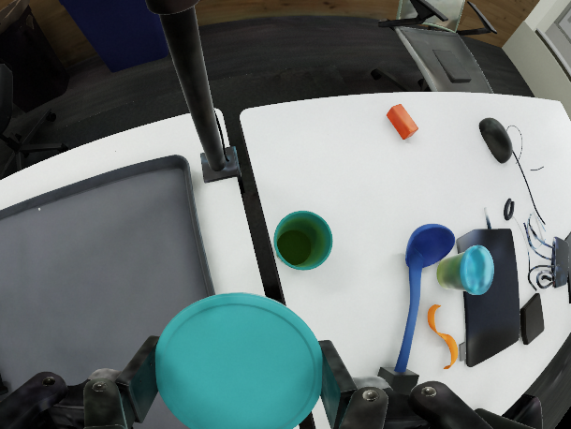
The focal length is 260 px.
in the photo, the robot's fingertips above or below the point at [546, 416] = above
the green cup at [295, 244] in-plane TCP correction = right: 62 millimeters, up: 6 millimeters
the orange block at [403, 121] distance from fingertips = 436 millimeters
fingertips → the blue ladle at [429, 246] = 350 millimeters
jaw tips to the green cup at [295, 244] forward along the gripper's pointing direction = 240 millimeters
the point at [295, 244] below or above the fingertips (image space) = above
